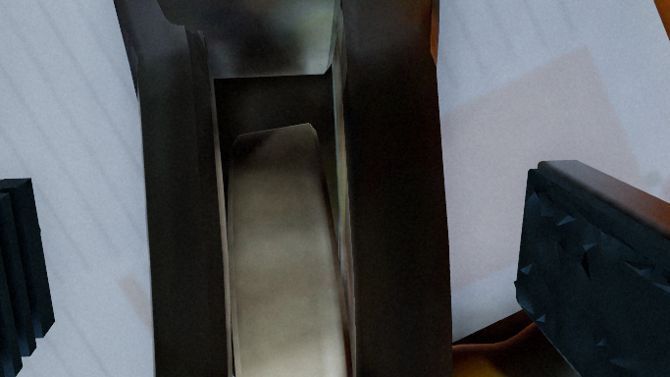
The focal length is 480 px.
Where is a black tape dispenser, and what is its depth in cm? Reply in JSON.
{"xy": [262, 97], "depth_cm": 10.1}
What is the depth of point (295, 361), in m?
0.056
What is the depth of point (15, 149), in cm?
11.2
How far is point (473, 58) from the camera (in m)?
0.111
